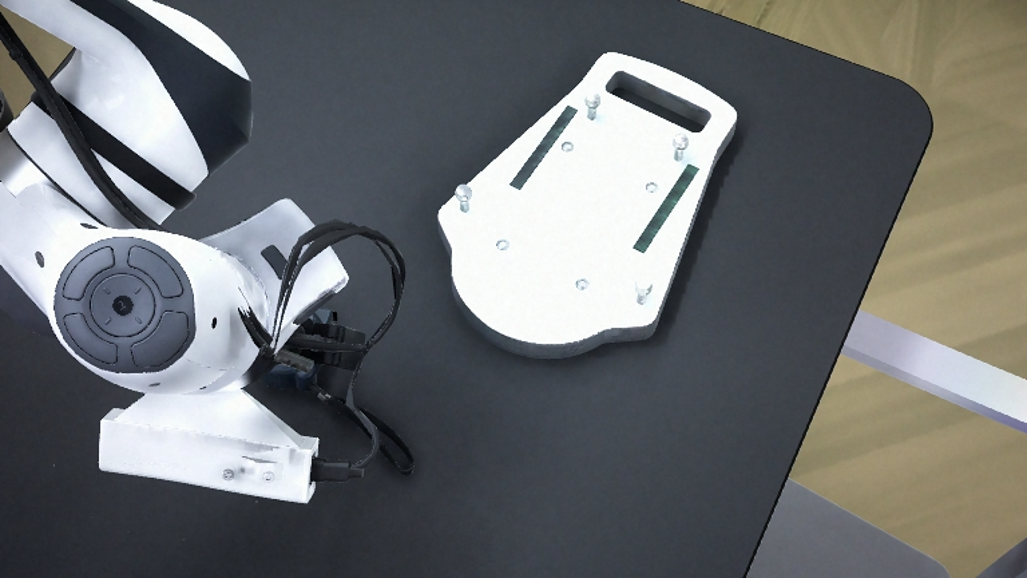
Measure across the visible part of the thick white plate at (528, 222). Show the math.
Physical size ≈ 17.0 cm
Edge pixels: (484, 168), (684, 249)
Size in pixels = √((684 − 484)² + (249 − 168)²) = 216 px
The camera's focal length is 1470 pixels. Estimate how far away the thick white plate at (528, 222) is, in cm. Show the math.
Distance = focal length × physical size / size in pixels = 1470 × 17.0 / 216 = 115.7 cm
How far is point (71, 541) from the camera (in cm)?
102.7
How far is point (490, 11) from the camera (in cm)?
126.8
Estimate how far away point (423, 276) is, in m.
1.14
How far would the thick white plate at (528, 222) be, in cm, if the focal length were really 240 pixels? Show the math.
Distance = focal length × physical size / size in pixels = 240 × 17.0 / 216 = 18.9 cm
